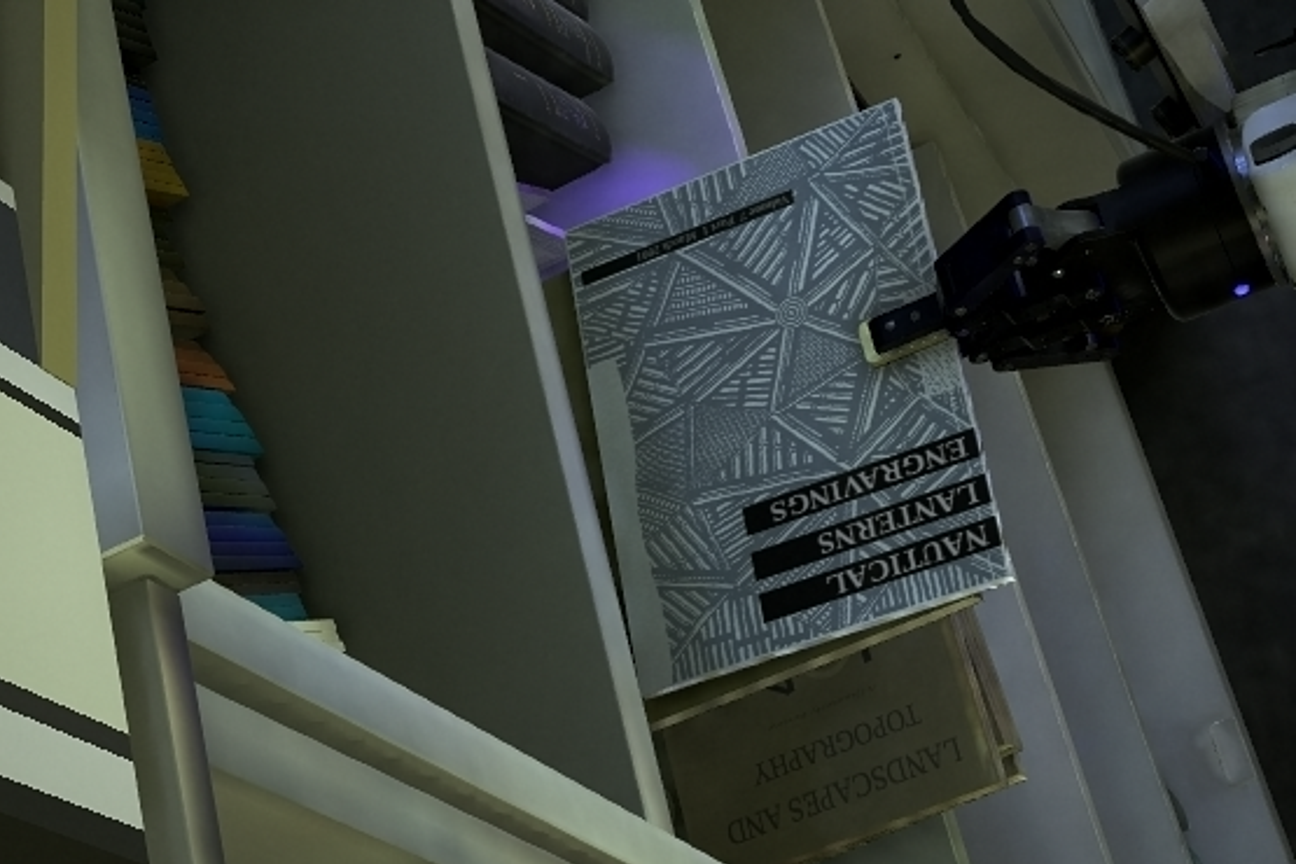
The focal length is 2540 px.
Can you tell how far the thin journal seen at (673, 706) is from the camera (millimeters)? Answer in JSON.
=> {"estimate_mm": 1126}
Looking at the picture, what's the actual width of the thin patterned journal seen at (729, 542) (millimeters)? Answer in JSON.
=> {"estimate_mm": 174}
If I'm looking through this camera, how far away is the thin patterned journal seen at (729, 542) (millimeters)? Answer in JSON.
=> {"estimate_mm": 1129}
